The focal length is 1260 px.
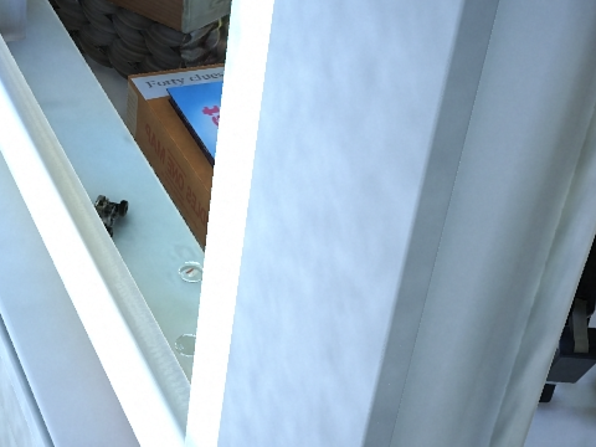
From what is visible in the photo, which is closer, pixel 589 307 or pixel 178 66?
pixel 589 307

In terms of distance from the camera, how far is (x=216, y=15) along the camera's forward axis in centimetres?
111.6

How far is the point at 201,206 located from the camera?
974mm

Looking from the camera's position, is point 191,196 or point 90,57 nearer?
point 191,196

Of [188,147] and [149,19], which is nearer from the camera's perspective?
[188,147]

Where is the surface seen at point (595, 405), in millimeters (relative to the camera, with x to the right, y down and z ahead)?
(212, 130, 900)

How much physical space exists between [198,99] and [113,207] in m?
0.206

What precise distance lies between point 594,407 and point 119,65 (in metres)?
0.533

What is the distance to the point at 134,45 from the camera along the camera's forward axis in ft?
3.723

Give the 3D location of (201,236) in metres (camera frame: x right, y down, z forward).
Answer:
(-0.075, 0.010, 0.985)

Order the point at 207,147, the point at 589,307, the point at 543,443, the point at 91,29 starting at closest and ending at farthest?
the point at 589,307, the point at 543,443, the point at 207,147, the point at 91,29

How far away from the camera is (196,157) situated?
3.251ft

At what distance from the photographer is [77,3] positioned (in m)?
1.157

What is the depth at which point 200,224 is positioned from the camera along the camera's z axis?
983 millimetres

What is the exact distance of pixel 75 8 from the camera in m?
1.158

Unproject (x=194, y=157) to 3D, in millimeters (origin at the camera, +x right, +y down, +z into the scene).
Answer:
(-81, -52, 991)

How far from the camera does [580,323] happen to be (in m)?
0.801

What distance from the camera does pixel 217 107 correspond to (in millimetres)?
1035

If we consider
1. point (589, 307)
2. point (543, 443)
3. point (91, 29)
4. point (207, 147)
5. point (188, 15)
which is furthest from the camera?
point (91, 29)

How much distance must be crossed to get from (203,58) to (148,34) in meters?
0.055

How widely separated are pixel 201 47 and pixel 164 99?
0.101 meters

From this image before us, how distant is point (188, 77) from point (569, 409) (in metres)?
0.430

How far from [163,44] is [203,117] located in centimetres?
12.5
